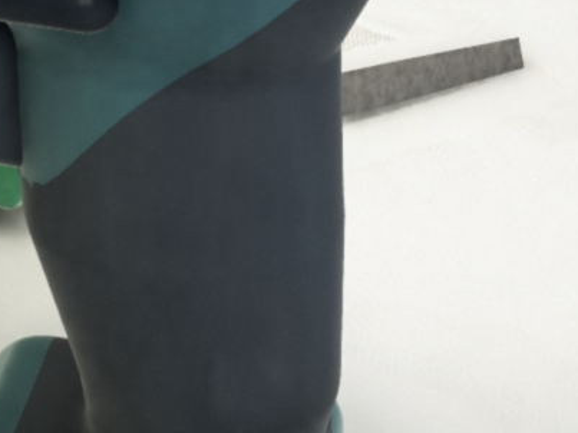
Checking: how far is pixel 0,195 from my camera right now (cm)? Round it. 28 centimeters
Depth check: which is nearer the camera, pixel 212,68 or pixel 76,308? pixel 212,68
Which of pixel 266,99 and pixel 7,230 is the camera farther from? pixel 7,230
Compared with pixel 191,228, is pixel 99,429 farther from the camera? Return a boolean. true
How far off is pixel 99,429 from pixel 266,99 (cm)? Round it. 7 centimeters
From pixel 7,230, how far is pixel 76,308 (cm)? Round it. 16 centimeters
